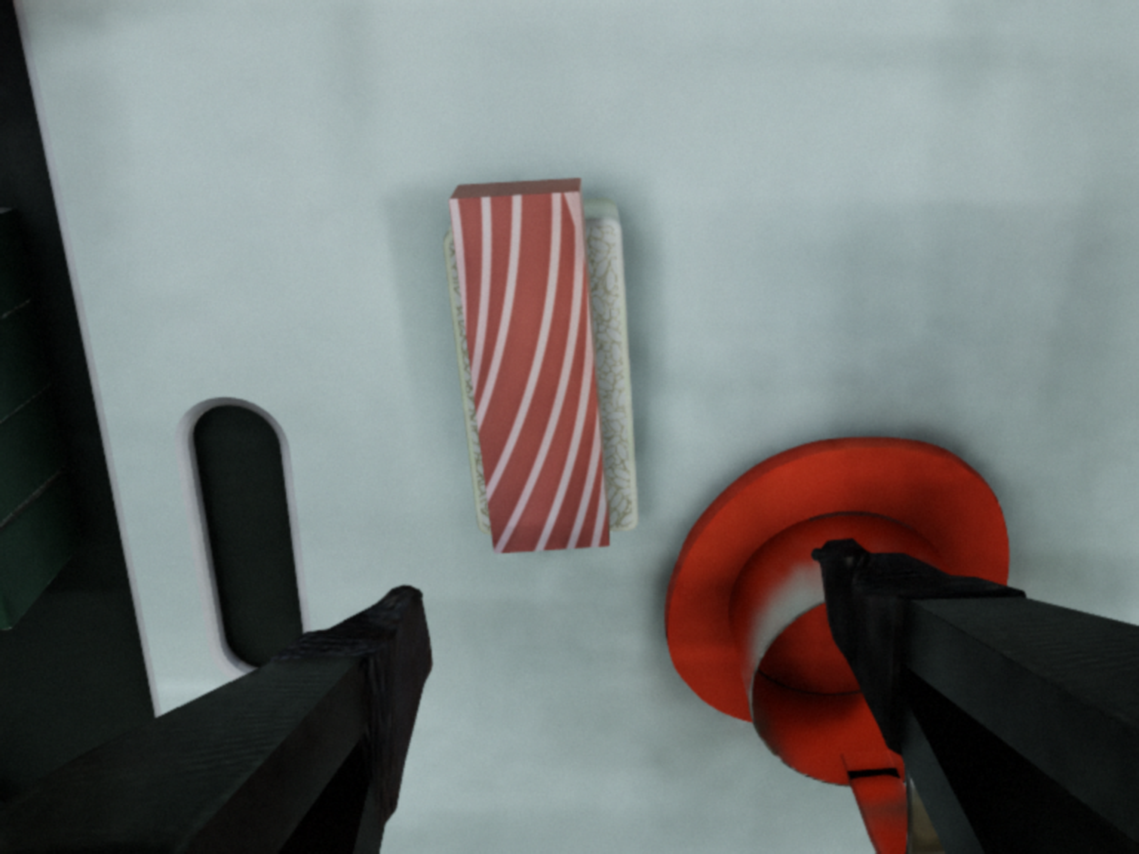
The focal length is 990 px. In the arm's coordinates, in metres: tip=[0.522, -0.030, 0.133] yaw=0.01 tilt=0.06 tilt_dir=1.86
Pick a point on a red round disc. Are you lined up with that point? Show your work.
Red round disc: pixel (708, 561)
Where the gripper would land: (604, 409)
Gap right in the picture: about 0.024 m
Gap up in the picture: about -0.047 m
Picture right, in the arm's axes = (cos(yaw), sin(yaw)) = (cos(0.01), sin(0.01)) = (1.000, 0.010)
Picture up, in the arm's axes = (-sin(yaw), cos(yaw)) = (-0.010, 1.000)
Move = gap right * picture right + gap up * picture up = 0.024 * (1.000, 0.010) + (-0.047) * (-0.010, 1.000) = (0.024, -0.047) m
Goal = tip + move = (0.522, -0.030) + (0.024, -0.047) = (0.546, -0.077) m
Length of the move = sqrt(0.024^2 + (-0.047)^2) = 0.053 m
Lined up (within 0.02 m)? 0.053 >= 0.02, so no
